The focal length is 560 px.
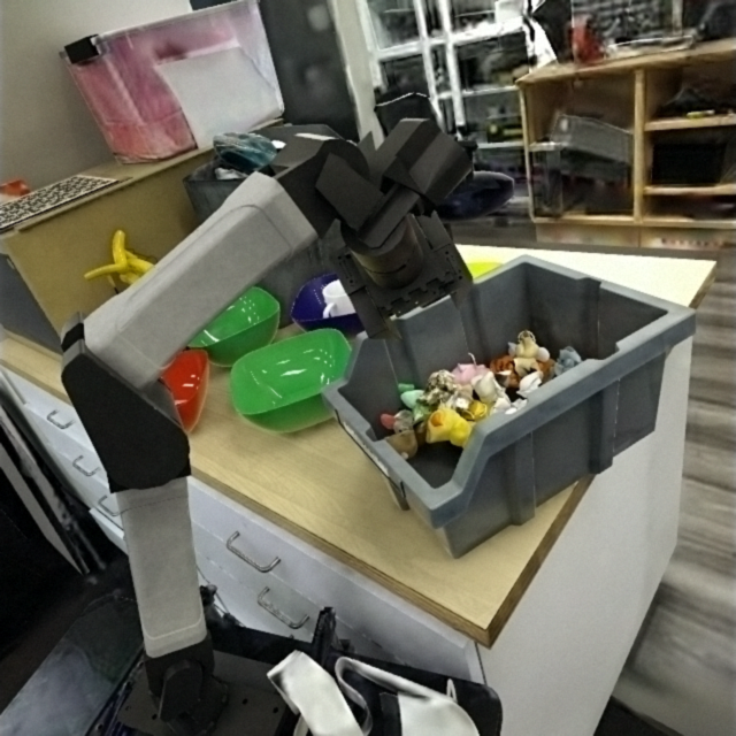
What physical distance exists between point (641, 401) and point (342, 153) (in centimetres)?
45.8

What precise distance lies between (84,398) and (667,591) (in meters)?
1.51

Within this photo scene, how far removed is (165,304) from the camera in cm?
41.0

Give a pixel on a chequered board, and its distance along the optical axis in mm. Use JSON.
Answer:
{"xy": [43, 204], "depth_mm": 1177}

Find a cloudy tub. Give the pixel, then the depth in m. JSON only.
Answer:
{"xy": [144, 70], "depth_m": 1.220}

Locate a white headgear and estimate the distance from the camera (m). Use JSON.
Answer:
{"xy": [326, 717], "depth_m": 0.478}

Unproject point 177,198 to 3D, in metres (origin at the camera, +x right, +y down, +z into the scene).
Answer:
(-0.437, -0.389, 1.289)

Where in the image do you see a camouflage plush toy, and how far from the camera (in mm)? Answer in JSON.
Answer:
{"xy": [438, 391], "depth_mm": 728}

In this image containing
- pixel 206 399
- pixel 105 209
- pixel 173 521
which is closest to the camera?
pixel 173 521

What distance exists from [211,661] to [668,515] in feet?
3.65

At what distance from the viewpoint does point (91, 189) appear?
1.20m

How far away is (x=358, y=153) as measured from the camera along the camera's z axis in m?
0.42

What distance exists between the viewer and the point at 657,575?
132.4 cm

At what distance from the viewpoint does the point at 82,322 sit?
1.409ft

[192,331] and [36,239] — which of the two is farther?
[36,239]

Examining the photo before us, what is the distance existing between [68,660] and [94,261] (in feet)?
2.52

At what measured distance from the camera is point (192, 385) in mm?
1035

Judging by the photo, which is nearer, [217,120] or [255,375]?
[255,375]

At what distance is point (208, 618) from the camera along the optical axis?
773 millimetres

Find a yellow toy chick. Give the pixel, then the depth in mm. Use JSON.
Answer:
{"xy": [449, 426], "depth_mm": 695}

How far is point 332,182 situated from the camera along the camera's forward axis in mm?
414

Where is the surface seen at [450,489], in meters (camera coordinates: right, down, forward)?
(0.079, 0.116, 0.538)
